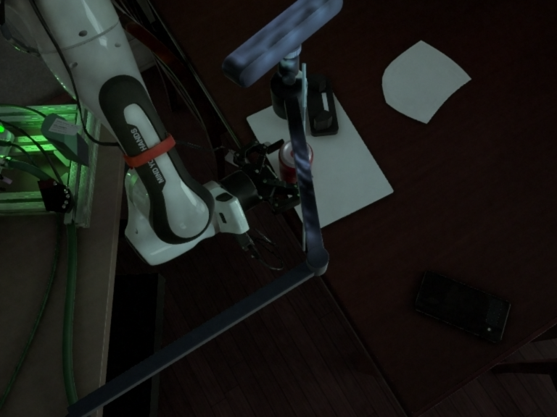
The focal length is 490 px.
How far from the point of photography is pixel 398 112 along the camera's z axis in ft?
3.52

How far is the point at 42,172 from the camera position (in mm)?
961

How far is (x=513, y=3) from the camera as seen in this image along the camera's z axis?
1.15m

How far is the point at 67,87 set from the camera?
2.076 feet

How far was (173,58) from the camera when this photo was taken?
3.603 ft

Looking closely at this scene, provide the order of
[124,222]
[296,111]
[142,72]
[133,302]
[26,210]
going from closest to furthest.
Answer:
[296,111] < [26,210] < [133,302] < [124,222] < [142,72]

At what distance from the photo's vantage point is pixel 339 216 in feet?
3.27

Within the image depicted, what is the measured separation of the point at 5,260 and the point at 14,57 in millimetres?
1434

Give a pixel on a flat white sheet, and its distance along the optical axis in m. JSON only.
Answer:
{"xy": [425, 76], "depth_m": 1.095}

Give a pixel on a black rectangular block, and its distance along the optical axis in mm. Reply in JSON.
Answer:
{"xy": [327, 112], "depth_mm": 1017}

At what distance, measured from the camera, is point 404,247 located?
979mm

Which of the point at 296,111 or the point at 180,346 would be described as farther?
the point at 296,111

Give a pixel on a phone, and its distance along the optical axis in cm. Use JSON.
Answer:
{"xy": [487, 321], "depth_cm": 91.3}

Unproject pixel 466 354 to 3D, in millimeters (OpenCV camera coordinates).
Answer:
(351, 273, 911)

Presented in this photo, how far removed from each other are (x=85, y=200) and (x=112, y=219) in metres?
0.06

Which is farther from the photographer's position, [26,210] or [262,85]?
[262,85]

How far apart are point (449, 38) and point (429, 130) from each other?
244 millimetres

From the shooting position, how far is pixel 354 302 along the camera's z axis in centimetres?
94.9

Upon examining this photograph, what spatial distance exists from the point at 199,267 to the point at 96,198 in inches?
30.82

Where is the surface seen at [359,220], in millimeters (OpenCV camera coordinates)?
(166, 25, 1000)
